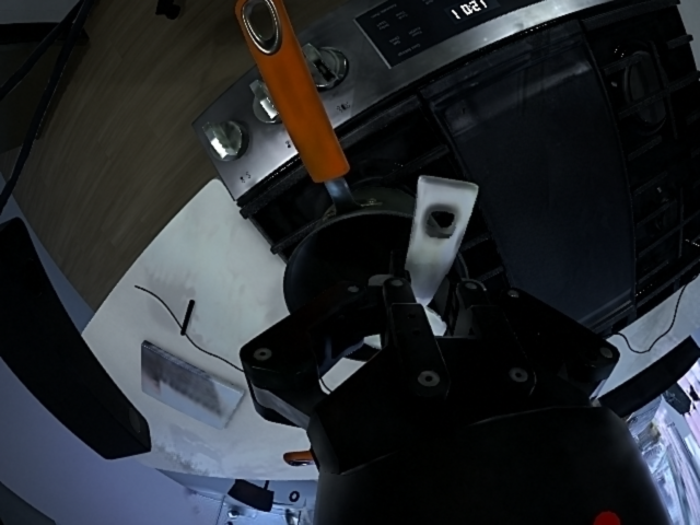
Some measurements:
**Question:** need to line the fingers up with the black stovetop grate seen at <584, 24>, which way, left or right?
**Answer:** right

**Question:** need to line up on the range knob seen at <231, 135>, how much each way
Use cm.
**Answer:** left 19.3, then up 7.9

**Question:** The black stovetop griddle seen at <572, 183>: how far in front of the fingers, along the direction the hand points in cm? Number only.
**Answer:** 18.1

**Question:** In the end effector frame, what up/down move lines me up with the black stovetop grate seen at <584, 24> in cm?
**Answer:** up 24.3

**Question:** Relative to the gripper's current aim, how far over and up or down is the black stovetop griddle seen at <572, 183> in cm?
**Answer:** right 23.7, then up 3.9

